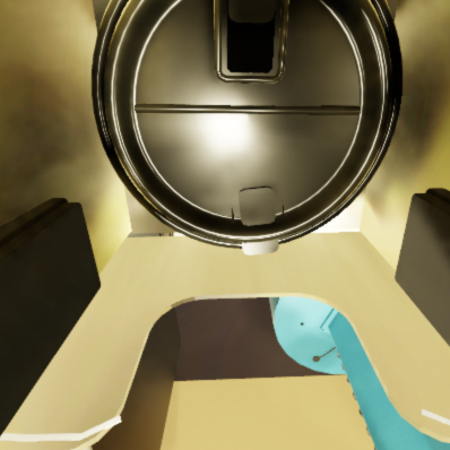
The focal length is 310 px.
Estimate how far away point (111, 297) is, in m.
0.094
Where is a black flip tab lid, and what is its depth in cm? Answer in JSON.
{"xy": [291, 70], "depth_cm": 8.3}
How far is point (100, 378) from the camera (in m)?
0.068
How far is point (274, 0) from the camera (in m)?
0.072
